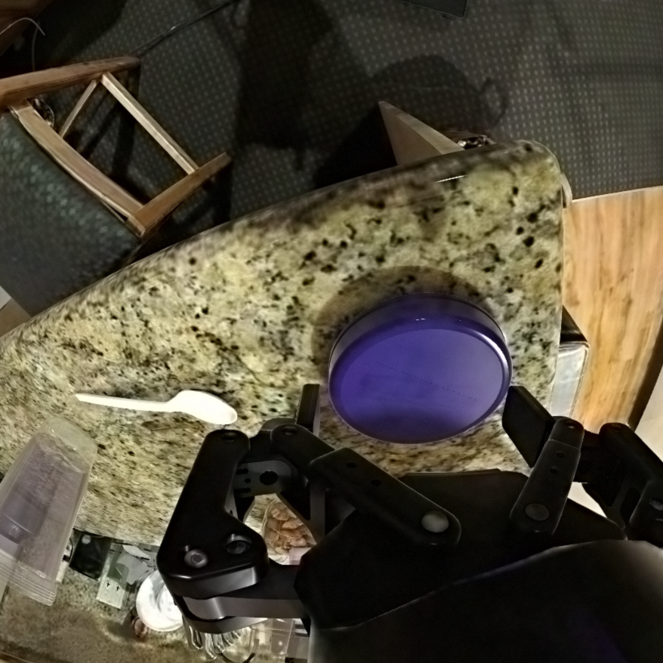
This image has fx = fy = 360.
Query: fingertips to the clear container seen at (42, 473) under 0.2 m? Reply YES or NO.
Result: NO.
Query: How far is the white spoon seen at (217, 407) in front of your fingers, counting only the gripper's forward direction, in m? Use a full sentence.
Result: The forward offset of the white spoon seen at (217, 407) from the gripper's fingertips along the tool axis is 0.074 m.
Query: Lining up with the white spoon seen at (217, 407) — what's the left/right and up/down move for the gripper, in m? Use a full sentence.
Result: To center the white spoon seen at (217, 407) on the tool axis, the gripper moves 0.127 m to the left and 0.050 m down.
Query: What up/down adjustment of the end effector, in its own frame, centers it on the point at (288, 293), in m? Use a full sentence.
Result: In the end effector frame, the vertical misalignment between the approach axis and the point at (288, 293) is 0.041 m up.
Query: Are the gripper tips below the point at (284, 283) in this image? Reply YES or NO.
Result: YES.
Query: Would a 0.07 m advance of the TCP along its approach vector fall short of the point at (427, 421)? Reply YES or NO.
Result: NO.
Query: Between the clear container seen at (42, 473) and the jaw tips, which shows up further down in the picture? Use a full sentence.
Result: The clear container seen at (42, 473) is further down in the picture.
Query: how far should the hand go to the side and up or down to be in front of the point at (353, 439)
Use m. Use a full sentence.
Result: Lining the jaws up with the point at (353, 439) requires a translation of 0.026 m to the left and 0.084 m down.
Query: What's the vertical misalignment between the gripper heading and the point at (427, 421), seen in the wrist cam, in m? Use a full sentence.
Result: On the wrist cam picture, the point at (427, 421) is away from where the fingers aim, vertically, by 0.045 m down.
